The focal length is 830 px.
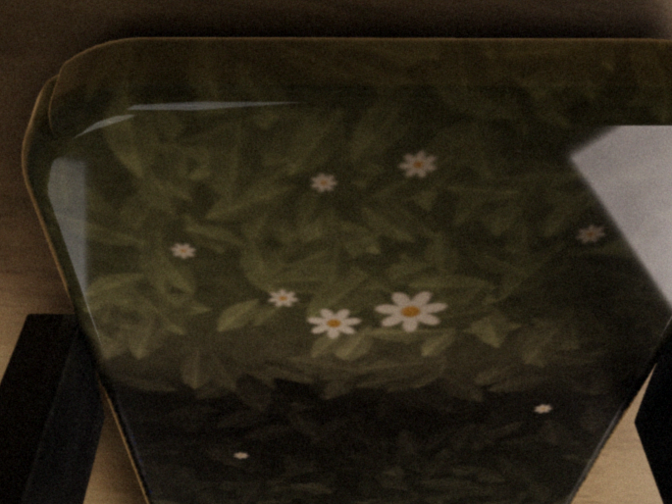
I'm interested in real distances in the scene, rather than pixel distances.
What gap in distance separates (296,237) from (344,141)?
14 millimetres

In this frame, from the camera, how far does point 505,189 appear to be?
82mm

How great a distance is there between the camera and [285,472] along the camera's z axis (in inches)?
5.16

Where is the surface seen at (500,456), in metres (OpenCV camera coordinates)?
(0.025, 0.031, 0.127)

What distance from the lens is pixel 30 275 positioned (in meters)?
0.118

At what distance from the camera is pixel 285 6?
0.085 m

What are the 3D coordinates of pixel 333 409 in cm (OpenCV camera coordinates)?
(0.0, 2.2, 11.6)

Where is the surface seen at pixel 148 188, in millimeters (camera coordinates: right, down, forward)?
(-19, -6, 81)

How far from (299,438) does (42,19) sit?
0.225 feet

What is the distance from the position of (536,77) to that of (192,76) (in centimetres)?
3.1

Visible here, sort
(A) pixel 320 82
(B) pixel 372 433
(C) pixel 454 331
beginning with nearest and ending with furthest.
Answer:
(A) pixel 320 82, (C) pixel 454 331, (B) pixel 372 433

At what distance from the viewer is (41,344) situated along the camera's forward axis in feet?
0.327

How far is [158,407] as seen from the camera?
0.115 metres

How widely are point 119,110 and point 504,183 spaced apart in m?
0.037

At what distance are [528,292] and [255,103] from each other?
40mm

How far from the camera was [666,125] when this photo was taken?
7.6 cm

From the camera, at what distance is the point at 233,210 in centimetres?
8.4

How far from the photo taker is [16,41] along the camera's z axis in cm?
8.7

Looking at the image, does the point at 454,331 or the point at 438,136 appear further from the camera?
the point at 454,331

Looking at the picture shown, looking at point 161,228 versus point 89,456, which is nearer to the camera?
point 161,228

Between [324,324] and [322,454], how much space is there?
0.114ft

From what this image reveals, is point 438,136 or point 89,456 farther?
point 89,456

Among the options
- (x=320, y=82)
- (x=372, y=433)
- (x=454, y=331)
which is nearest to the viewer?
(x=320, y=82)
